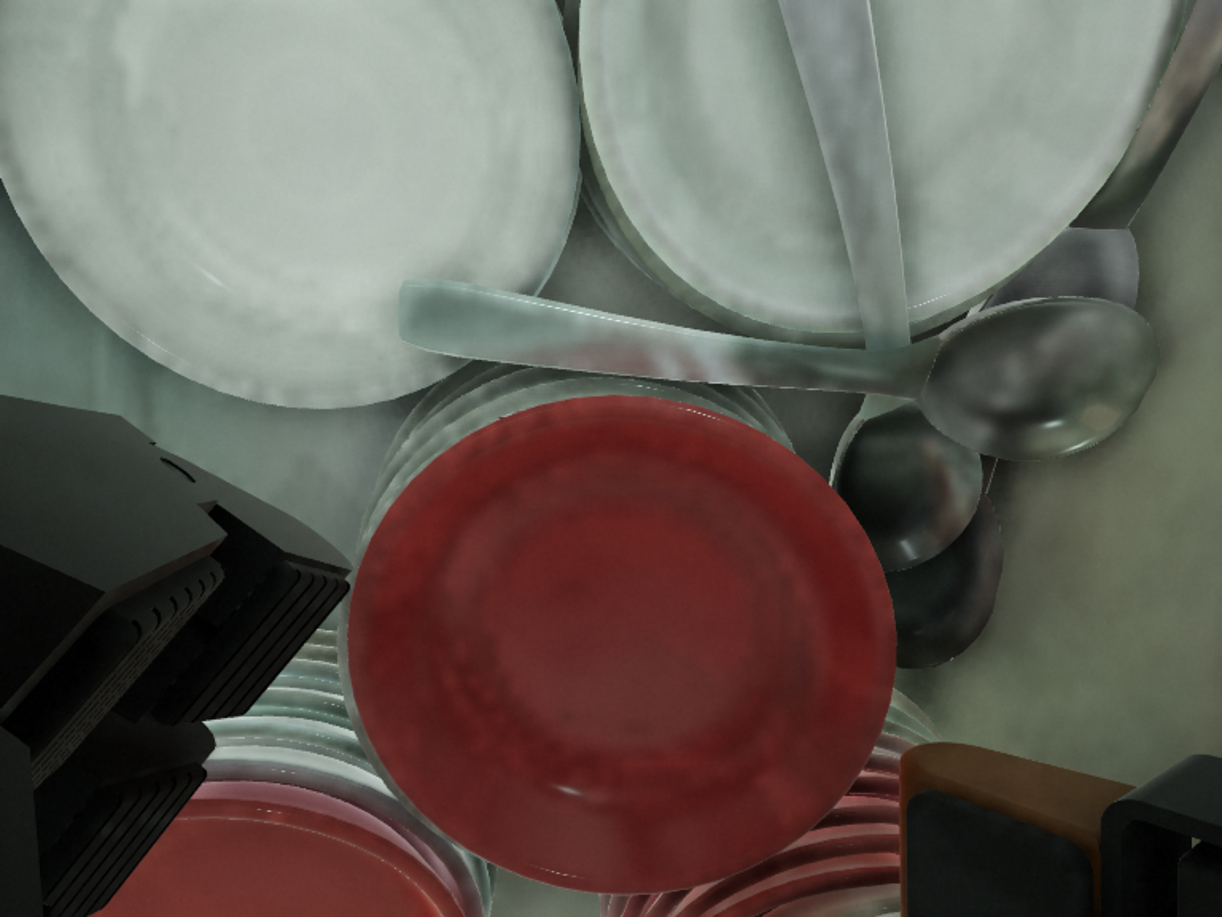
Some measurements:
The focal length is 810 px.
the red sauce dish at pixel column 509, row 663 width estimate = 9.4 cm
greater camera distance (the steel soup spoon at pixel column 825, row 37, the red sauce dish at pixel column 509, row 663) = The red sauce dish
